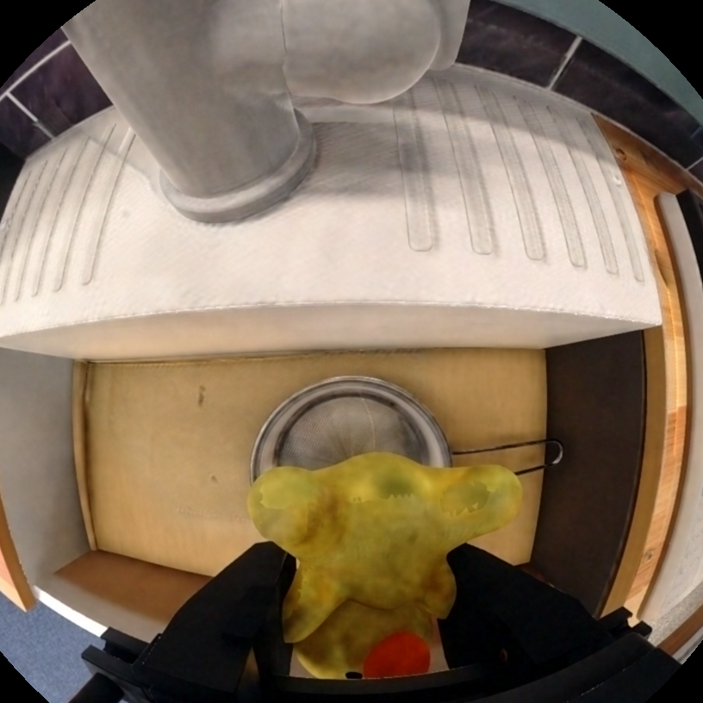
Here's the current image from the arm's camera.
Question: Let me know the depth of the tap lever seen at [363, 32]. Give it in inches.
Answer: About 1.2 in.

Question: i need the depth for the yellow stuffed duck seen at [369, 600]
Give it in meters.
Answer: Maybe 0.046 m.

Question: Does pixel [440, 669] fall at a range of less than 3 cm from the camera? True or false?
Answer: false

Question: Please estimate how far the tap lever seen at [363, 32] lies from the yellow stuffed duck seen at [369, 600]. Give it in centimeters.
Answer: Around 10.1 cm, point to point.

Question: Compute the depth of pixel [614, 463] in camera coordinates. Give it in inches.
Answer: It's 3.9 in away.

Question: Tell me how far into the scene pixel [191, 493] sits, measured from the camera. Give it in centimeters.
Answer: About 15.8 cm from the camera.

